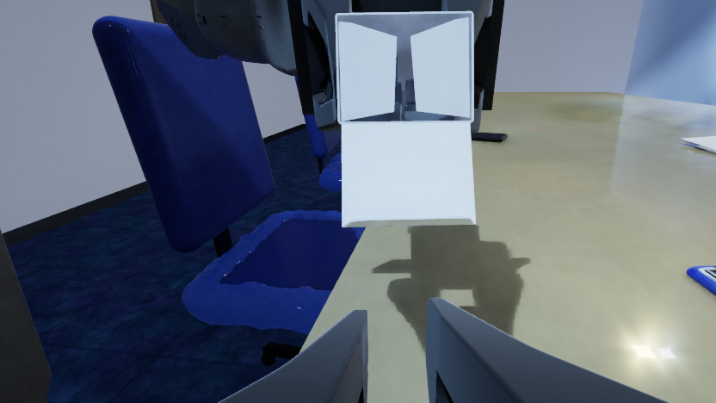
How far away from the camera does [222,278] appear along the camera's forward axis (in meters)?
0.906

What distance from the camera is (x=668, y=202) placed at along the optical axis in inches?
17.05

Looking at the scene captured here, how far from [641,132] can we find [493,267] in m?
0.896

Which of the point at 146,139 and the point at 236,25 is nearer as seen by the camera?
the point at 236,25

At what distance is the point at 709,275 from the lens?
0.260 metres

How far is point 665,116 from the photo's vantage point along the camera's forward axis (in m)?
1.217

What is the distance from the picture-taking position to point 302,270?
92.3 centimetres

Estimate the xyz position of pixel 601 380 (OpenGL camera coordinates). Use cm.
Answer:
(2.0, -1.5, -3.1)

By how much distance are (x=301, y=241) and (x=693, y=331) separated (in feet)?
3.071

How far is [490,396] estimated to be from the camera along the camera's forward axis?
0.034 meters

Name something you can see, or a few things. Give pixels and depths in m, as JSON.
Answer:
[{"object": "white box", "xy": [432, 176], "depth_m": 0.084}]

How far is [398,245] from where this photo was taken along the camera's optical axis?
0.350 m

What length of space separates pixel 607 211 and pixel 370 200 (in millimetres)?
429

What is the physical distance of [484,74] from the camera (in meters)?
0.170

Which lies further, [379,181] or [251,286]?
[251,286]

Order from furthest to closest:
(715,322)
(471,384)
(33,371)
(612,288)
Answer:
1. (33,371)
2. (612,288)
3. (715,322)
4. (471,384)

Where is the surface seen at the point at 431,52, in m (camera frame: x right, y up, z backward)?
(0.017, 0.033, -0.086)

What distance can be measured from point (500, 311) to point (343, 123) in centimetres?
20.8
